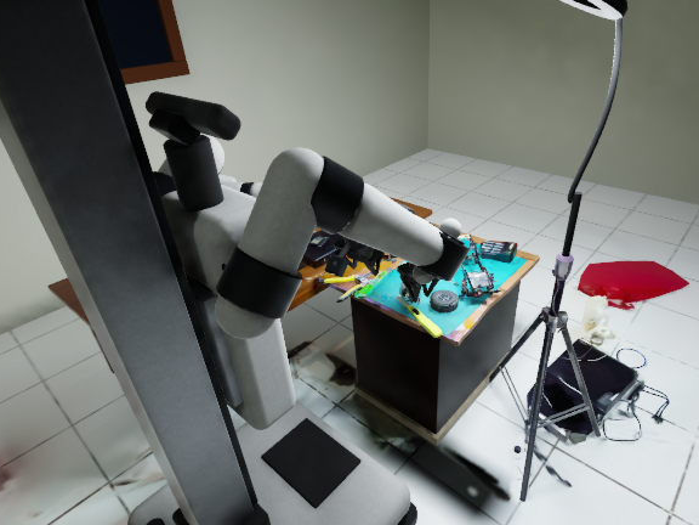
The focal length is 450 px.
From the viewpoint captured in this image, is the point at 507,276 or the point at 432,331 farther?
the point at 507,276

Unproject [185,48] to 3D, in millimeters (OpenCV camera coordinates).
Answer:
(-746, -979, 2090)

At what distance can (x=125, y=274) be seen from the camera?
1.851ft

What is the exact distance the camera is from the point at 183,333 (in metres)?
0.652

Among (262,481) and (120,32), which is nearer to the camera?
(262,481)

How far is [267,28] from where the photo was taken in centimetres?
234.5

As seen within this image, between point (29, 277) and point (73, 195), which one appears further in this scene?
point (29, 277)

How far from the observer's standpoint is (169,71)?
2.044 metres

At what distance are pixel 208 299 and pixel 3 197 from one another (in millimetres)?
1631

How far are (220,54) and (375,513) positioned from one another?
2.109 m

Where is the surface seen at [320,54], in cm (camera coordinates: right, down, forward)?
(-16.2, -122.3, 263.3)

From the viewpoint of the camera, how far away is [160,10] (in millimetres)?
1947

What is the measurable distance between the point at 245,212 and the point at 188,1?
1.874 m

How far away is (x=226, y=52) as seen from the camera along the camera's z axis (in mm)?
2232

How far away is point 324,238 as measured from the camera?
4.960 feet

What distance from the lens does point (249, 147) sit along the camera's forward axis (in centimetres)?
249.4

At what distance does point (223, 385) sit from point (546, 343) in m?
0.747
